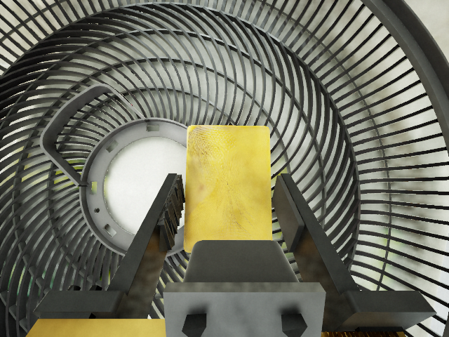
distance left right from fingers to the black round fan guard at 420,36? Reply in plain English.
The side-to-side move that centers the gripper on the black round fan guard is 148 mm right.

In the approach direction, what's the distance between the fingertips and the black round fan guard? Reply in plain English.
Along the tool axis, the black round fan guard sits beyond the tool tip by 62 mm.

Quick check: pixel 257,179 or pixel 48,36, which is closer to the claw? Reply in plain English.
Comparing distances from the fingertips to pixel 257,179 and to pixel 48,36, the shorter one belongs to pixel 257,179.

